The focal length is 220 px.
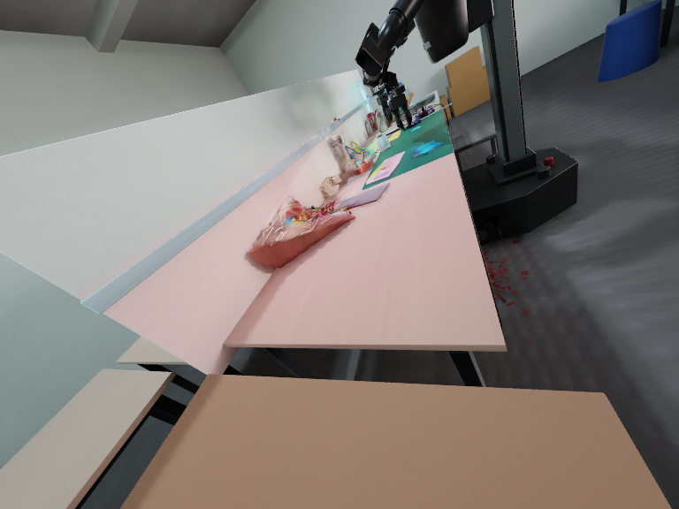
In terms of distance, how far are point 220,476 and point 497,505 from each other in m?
0.383

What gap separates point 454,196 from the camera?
603mm

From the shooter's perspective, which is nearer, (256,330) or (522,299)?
(256,330)

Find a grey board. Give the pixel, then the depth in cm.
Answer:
(368, 195), 92.3 cm

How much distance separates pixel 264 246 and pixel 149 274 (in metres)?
0.315

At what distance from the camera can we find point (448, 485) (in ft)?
0.717

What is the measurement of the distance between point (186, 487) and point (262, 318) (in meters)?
0.342

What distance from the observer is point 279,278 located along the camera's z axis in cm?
77.9

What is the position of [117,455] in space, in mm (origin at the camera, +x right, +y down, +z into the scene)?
(-593, 536, 581)

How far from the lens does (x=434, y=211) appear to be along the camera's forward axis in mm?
598

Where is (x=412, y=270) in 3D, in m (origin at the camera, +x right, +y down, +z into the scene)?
(0.158, 0.035, 0.471)

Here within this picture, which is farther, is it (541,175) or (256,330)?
(541,175)

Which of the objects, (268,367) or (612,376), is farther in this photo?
(268,367)

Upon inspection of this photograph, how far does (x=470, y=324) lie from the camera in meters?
0.325

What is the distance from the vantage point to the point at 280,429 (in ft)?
1.159

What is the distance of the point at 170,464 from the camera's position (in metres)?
0.413

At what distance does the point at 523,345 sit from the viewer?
890 millimetres

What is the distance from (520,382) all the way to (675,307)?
22.49 inches
